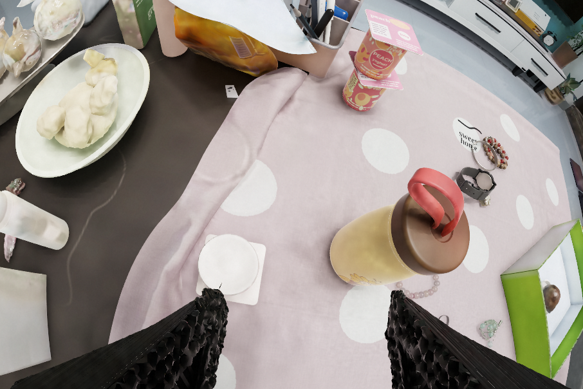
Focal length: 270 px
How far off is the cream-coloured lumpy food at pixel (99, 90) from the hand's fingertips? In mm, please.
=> 288 mm.
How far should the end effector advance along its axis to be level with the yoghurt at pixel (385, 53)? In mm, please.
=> 228 mm.
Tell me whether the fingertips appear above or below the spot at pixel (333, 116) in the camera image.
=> Below.
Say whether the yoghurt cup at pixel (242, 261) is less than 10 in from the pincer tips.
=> Yes.
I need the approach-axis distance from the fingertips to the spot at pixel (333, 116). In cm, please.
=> 29.0 cm.
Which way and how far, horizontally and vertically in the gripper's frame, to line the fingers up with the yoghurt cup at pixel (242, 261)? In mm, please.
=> Left 51 mm, down 49 mm.
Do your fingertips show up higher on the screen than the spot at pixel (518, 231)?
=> No.
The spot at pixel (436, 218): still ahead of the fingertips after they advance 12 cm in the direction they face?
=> No.
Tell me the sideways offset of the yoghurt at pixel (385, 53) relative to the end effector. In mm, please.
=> Right 80 mm.
